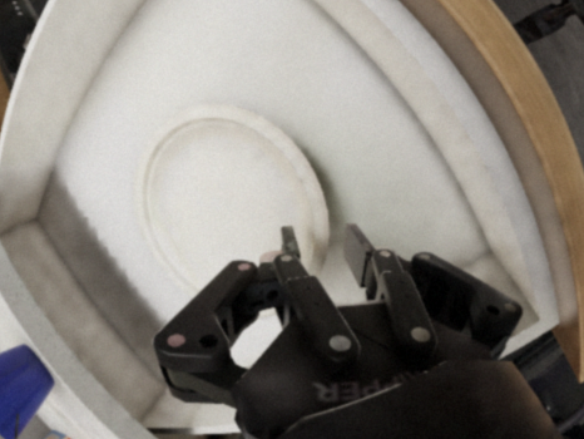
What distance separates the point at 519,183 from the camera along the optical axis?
0.104 metres

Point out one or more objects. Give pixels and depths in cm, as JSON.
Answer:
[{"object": "blue plastic cup", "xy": [20, 369], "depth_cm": 14.1}]

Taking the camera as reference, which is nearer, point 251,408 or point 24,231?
point 251,408

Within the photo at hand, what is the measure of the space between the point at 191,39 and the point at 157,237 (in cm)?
18.4

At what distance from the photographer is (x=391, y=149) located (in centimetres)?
20.2

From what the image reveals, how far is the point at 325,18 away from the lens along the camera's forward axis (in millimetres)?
179

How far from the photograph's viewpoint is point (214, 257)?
25.0 cm

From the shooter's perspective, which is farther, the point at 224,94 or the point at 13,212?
the point at 13,212

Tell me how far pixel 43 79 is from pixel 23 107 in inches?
1.40

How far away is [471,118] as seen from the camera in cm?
10.2

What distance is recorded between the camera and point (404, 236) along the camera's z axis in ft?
0.725

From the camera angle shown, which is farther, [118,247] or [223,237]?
[118,247]

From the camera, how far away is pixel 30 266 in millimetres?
307

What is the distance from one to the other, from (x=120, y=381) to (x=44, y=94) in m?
0.401

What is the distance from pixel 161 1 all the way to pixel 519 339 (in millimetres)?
374

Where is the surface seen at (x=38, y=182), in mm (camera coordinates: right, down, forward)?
(-348, -56, 292)

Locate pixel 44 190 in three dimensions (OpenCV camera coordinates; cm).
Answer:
(-36.4, -4.8, 31.9)

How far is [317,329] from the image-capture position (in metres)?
0.079
